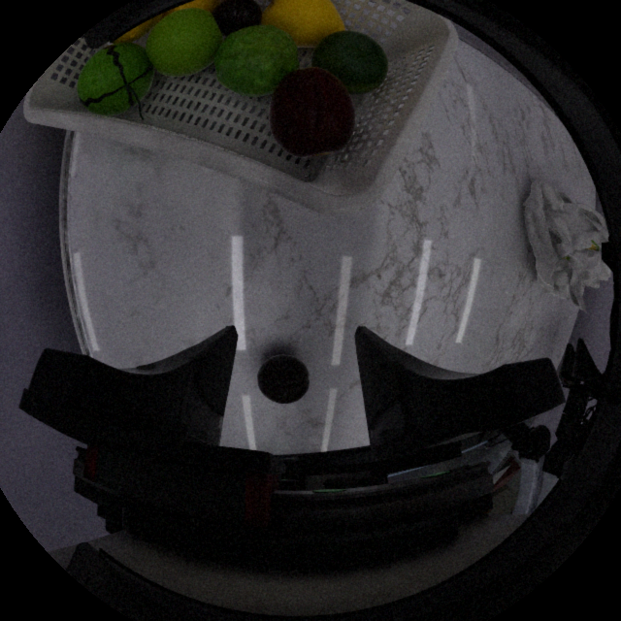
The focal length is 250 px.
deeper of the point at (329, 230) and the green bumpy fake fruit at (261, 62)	The point at (329, 230)
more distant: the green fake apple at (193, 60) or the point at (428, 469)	The point at (428, 469)
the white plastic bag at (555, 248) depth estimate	22.7 cm
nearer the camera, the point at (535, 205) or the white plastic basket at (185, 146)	The white plastic basket at (185, 146)
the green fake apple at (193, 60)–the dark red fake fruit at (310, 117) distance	13.2 cm
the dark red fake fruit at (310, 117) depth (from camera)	14.1 cm
